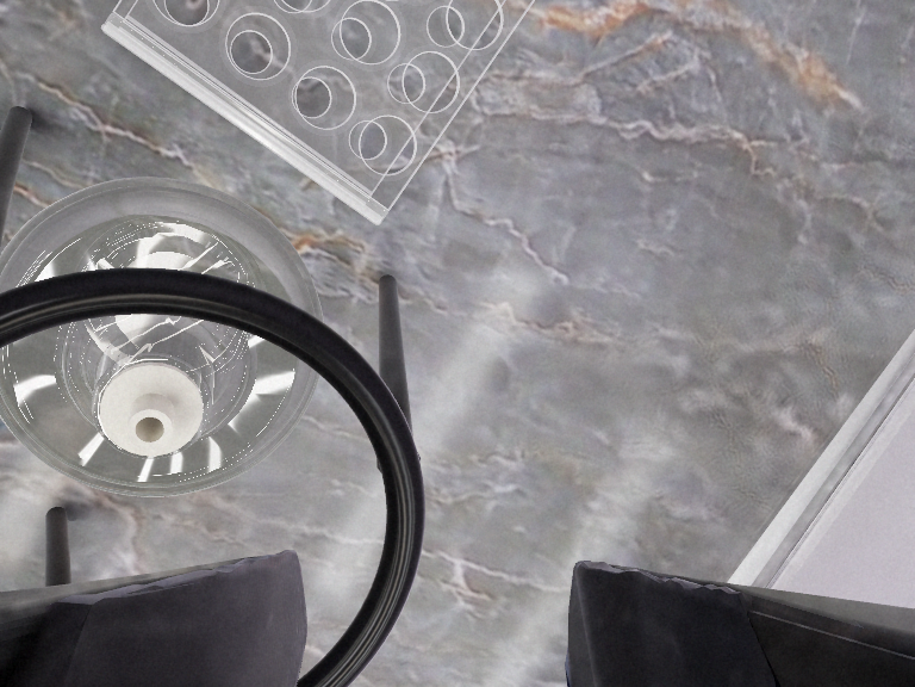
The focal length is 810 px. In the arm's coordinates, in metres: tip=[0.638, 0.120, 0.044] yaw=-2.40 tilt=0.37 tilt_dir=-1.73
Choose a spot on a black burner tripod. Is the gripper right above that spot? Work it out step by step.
Black burner tripod: pixel (356, 384)
Going straight down, the gripper lands at: (363, 402)
Error right in the picture ≈ -0.002 m
Error up in the picture ≈ 0.003 m
Picture right, in the arm's axes = (cos(yaw), sin(yaw)) = (cos(-2.40), sin(-2.40)) = (-0.737, -0.675)
Picture up, in the arm's axes = (-sin(yaw), cos(yaw)) = (0.675, -0.737)
Move = error right · picture right + error up · picture up = -0.002 · (-0.737, -0.675) + 0.003 · (0.675, -0.737) = (0.003, -0.001) m
Target = tip + move = (0.638, 0.120) + (0.003, -0.001) = (0.641, 0.119) m
Distance to move = √(0.003² + (-0.001)²) = 0.003 m
Lined up (within 0.02 m)? 0.003 < 0.02, so yes
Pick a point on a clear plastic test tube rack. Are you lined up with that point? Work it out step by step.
Clear plastic test tube rack: pixel (277, 123)
Going straight down, the gripper lands at: (363, 402)
Error right in the picture ≈ -0.002 m
Error up in the picture ≈ 0.037 m
Picture right, in the arm's axes = (cos(yaw), sin(yaw)) = (cos(-2.40), sin(-2.40)) = (-0.737, -0.675)
Picture up, in the arm's axes = (-sin(yaw), cos(yaw)) = (0.675, -0.737)
Move = error right · picture right + error up · picture up = -0.002 · (-0.737, -0.675) + 0.037 · (0.675, -0.737) = (0.026, -0.026) m
Target = tip + move = (0.638, 0.120) + (0.026, -0.026) = (0.664, 0.094) m
Distance to move = √(0.026² + (-0.026)²) = 0.037 m
Lined up (within 0.02 m)? 0.037 ≥ 0.02, so no
